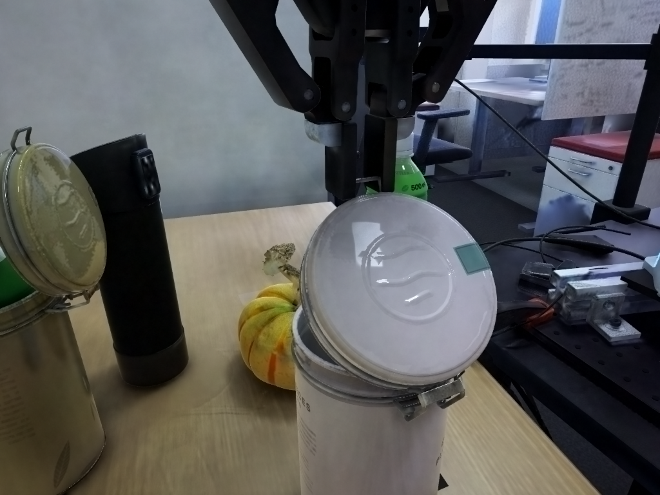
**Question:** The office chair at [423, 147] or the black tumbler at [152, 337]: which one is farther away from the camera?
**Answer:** The office chair is further away.

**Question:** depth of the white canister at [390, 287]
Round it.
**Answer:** I'd say 0.20 metres.

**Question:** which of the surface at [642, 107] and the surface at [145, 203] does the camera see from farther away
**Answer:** The surface at [642, 107], it's more distant.

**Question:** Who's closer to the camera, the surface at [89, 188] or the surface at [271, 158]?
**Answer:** Going with the surface at [89, 188].

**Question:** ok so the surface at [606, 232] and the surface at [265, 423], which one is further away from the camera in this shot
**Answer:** The surface at [606, 232].

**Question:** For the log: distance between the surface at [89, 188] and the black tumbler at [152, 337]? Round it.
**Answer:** They're about 0.16 metres apart.

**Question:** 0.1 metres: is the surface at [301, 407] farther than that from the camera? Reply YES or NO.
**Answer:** YES.

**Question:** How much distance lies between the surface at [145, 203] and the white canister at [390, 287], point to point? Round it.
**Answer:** Around 0.25 metres, point to point.

